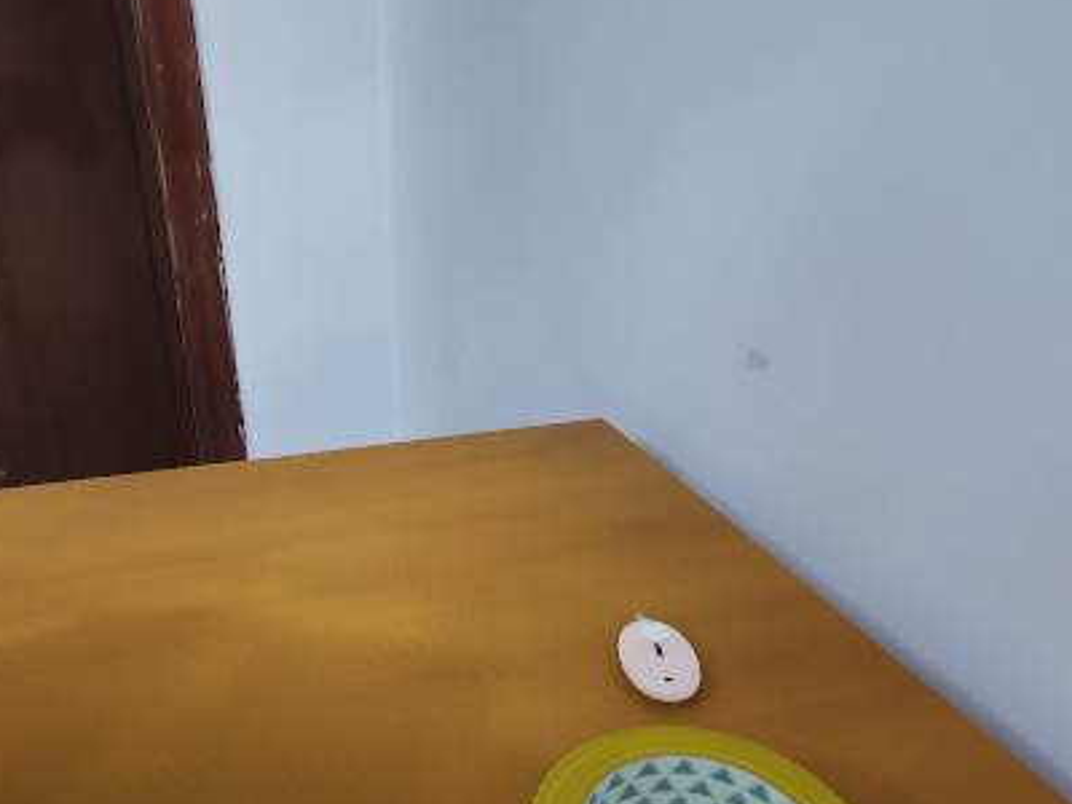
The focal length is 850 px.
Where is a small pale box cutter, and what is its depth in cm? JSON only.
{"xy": [663, 660], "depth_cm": 40.4}
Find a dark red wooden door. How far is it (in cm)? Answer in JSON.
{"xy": [213, 381], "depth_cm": 154.4}
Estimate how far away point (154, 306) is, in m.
1.630
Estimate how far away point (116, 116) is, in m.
1.478
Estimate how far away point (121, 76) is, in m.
1.456
